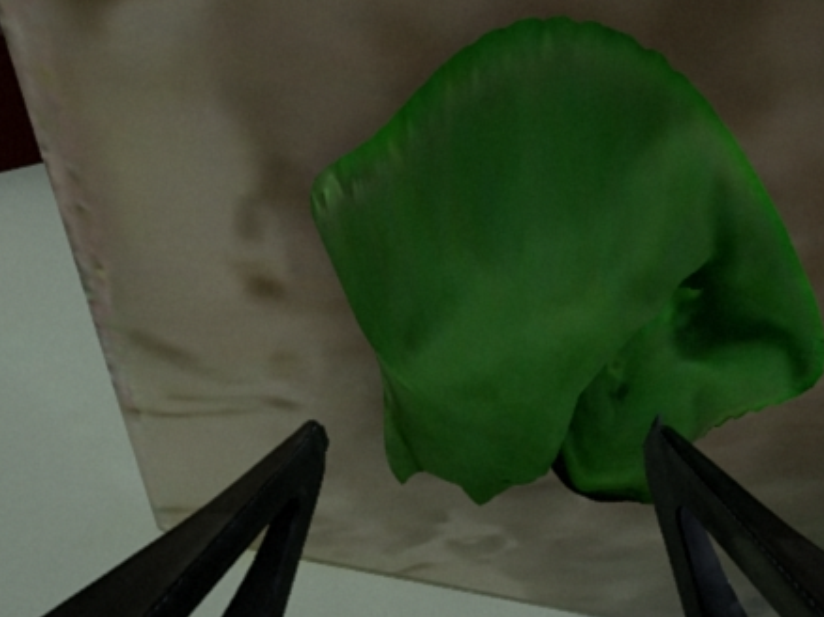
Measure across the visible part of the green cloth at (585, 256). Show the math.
True size ~ 12.4 cm
Endpoints: (384, 391), (742, 152)
Apparent size = sqrt((742 - 384)**2 + (391 - 152)**2) = 430 px
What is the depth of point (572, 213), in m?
0.082
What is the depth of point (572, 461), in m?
0.138
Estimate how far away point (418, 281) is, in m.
0.100
